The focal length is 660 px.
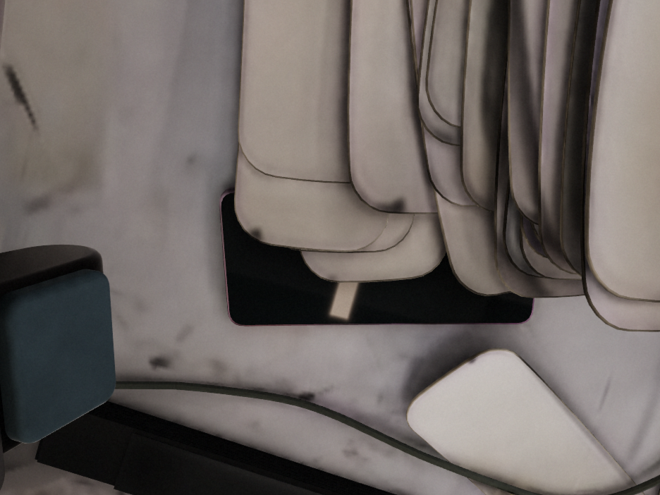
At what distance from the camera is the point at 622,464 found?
39.0 cm

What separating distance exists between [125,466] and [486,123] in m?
0.273

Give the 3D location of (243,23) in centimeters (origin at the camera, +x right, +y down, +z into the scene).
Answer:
(-3.8, -10.0, 29.9)

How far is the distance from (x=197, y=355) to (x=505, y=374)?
0.562 feet

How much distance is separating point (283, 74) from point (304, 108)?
1.8 cm

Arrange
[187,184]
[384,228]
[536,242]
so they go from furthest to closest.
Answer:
[187,184]
[384,228]
[536,242]

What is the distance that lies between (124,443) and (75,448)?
2.8 cm

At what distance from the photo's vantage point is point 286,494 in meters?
0.384

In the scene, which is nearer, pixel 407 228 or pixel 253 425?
pixel 407 228

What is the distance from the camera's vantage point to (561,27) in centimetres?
25.7

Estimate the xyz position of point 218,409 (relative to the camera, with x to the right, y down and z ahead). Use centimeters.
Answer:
(-6.5, 9.4, 39.2)

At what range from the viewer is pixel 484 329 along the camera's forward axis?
36.6 centimetres

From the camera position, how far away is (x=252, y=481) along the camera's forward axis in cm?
38.2

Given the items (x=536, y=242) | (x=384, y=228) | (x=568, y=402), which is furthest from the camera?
(x=568, y=402)

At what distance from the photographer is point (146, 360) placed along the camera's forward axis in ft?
1.258

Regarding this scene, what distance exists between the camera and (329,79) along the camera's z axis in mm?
303

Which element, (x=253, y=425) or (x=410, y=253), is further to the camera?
(x=253, y=425)

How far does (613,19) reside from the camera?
0.230 m

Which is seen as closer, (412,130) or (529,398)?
(412,130)

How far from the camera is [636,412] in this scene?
1.240ft

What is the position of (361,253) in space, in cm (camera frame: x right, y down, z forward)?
(1.5, 0.3, 31.8)

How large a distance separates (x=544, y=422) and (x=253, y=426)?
16.8cm

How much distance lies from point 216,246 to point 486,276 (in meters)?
0.144
